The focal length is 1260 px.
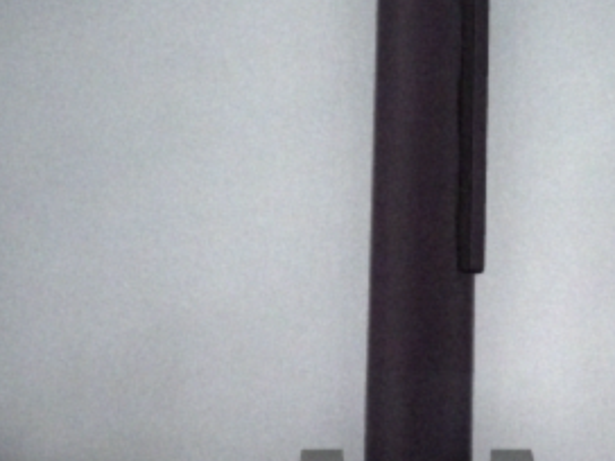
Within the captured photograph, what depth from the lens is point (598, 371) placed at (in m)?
0.169

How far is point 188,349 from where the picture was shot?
6.87 inches

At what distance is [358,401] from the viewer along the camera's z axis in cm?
17.2

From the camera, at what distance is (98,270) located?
0.579 feet

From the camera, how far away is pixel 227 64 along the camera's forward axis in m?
0.177

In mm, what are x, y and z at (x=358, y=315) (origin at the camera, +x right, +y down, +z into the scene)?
(7, 12, 174)

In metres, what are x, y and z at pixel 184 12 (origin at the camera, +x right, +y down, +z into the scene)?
(-0.017, -0.030, 0.179)

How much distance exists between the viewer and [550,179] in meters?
0.174

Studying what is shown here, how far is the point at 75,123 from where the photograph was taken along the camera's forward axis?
17.8 cm

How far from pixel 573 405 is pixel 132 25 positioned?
8.1 centimetres

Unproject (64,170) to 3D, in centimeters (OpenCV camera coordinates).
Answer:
(-3.3, -0.8, 17.8)

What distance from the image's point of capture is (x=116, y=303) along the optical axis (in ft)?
0.577

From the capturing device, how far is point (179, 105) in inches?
6.98
